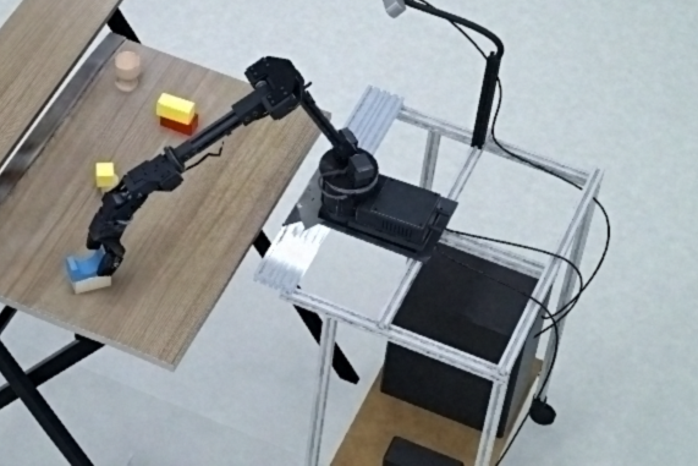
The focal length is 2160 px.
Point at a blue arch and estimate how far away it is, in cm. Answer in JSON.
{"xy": [81, 269], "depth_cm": 349.5}
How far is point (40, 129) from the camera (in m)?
3.76
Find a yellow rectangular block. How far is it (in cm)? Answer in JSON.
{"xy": [171, 111], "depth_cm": 374.4}
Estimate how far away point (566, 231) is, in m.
3.67
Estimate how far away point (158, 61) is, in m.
3.90
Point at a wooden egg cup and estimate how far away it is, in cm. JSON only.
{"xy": [122, 62], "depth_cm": 383.8}
